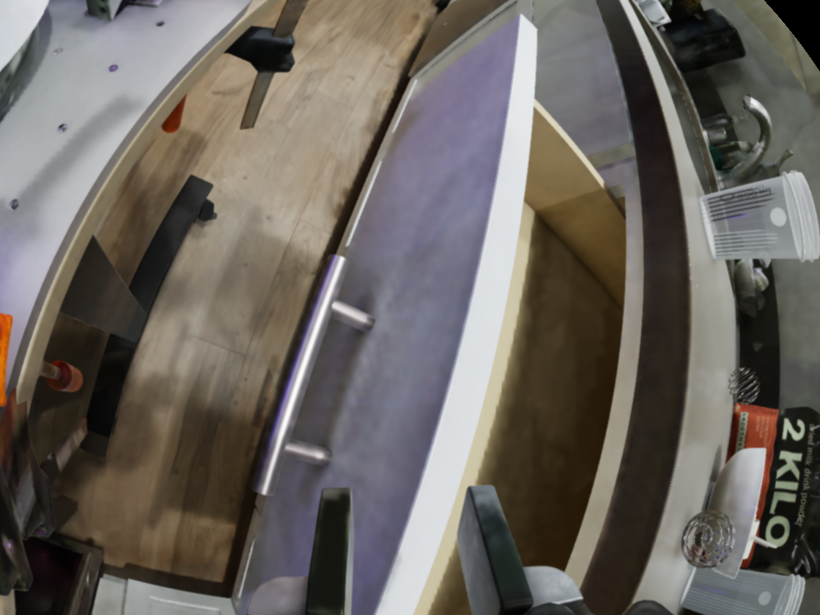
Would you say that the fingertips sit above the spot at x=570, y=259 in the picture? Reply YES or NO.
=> NO
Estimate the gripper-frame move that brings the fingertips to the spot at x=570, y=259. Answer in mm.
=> 229 mm right, 35 mm up, 340 mm forward
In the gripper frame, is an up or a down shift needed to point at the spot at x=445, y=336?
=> up
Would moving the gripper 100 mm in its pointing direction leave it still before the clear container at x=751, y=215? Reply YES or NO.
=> YES
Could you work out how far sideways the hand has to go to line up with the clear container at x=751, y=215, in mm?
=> 351 mm right
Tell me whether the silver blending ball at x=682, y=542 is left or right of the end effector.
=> right
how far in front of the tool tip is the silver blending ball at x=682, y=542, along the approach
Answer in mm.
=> 61 mm
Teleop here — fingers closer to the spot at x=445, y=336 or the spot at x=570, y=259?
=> the spot at x=445, y=336
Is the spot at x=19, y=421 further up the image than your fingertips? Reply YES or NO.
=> YES
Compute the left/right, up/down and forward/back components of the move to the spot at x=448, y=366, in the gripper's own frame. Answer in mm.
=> 18 mm right, 20 mm up, 52 mm forward
